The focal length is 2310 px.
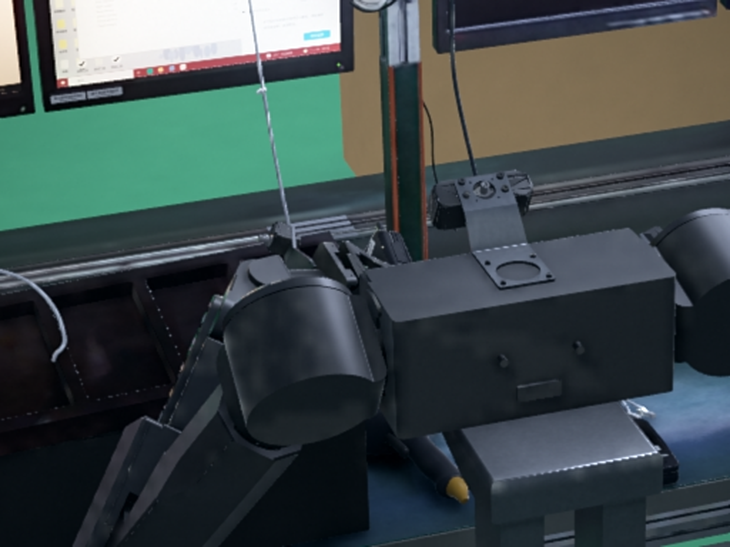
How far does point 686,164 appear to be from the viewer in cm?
361.0

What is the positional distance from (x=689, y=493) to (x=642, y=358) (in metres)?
0.75

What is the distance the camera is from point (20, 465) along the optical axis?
2.52 meters

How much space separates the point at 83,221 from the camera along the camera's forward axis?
3511 mm

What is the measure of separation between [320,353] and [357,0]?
0.86 meters

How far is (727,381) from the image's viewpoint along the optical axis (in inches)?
117.40

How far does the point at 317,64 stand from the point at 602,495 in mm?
961

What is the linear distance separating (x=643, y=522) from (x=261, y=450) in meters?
0.34

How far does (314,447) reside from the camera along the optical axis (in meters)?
2.62

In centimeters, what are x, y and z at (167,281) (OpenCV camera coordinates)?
(-23.2, 0.9, 270.8)

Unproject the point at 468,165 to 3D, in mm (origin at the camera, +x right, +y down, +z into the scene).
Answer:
(163, -170, 3642)

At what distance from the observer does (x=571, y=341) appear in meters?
2.02

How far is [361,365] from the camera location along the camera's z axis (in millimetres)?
1987

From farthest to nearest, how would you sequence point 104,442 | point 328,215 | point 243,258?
point 328,215, point 243,258, point 104,442

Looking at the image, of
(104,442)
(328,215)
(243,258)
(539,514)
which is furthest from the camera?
(328,215)

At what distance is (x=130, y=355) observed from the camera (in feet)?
8.59

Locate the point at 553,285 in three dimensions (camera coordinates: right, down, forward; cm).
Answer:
(16.5, 1.1, 201.9)

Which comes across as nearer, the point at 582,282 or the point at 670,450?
the point at 582,282

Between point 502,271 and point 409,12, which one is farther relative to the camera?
point 409,12

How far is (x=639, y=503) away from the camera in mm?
2009

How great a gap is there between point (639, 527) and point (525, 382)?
0.16 meters

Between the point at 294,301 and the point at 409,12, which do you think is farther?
the point at 409,12

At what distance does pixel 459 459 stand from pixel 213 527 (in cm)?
26.1
